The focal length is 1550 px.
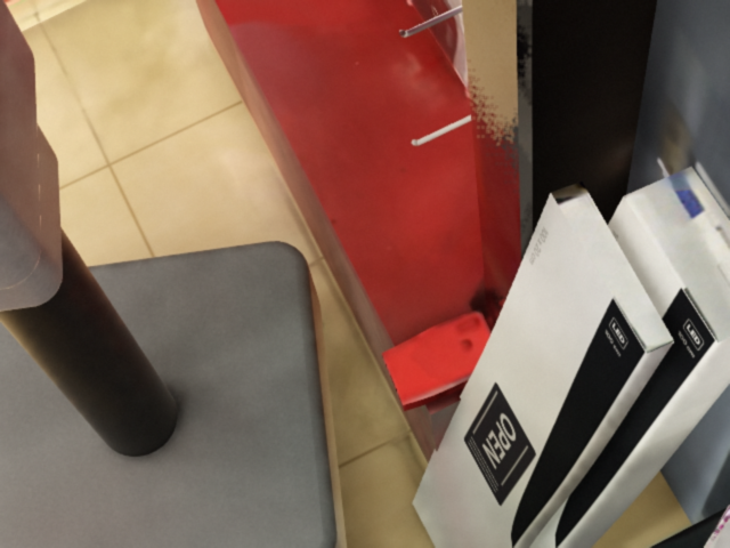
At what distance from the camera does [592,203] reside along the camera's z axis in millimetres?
1759

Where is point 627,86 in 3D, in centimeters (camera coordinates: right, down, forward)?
(30.7, -21.9, 181.1)

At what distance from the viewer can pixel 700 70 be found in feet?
5.279

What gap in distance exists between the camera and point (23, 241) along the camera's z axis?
155.3 centimetres

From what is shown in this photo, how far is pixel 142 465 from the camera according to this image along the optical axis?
2.476m

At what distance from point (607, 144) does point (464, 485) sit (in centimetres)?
68.0

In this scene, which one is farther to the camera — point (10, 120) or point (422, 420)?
point (422, 420)

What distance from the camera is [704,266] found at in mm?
1710

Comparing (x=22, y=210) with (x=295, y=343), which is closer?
(x=22, y=210)

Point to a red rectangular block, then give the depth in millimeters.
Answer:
(424,377), 2249 millimeters

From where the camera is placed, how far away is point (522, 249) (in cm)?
187.5

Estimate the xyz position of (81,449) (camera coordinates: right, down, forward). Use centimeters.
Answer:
(-45.6, 28.2, 249.5)

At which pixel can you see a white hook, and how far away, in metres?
(415, 30), 1.773 metres

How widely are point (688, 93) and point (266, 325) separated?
1050 mm

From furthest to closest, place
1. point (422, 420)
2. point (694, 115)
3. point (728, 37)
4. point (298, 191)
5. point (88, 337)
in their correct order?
point (298, 191) → point (422, 420) → point (88, 337) → point (694, 115) → point (728, 37)

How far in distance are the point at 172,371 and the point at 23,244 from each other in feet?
3.265

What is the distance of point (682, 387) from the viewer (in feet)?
5.849

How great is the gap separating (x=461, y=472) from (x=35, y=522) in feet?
2.231

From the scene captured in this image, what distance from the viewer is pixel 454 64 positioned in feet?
7.837
